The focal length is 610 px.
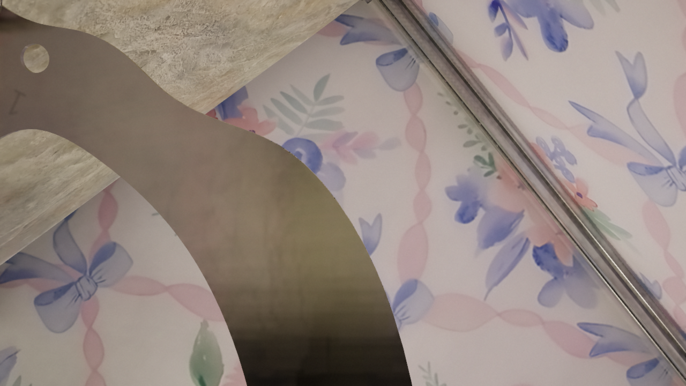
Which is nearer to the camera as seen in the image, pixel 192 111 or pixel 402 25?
pixel 192 111

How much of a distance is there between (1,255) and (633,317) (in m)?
0.815

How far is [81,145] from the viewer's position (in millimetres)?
82

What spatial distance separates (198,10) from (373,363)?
487 mm

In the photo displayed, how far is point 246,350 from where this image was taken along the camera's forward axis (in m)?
0.086

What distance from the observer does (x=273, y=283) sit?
85 millimetres

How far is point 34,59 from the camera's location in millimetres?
424

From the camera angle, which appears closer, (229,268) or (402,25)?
(229,268)

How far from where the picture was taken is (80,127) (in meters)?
0.082

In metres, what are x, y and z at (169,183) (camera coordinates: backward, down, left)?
(-0.083, -0.001, 0.024)

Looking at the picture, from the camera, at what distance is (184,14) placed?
0.512 m

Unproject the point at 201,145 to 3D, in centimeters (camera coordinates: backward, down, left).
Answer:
(-8.3, -0.6, 1.9)

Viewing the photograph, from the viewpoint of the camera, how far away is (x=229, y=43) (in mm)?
630

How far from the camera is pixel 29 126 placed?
8.2cm

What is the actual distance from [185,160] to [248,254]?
0.015 m

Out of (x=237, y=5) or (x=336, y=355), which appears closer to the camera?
(x=336, y=355)

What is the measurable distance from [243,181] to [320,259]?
0.59 inches
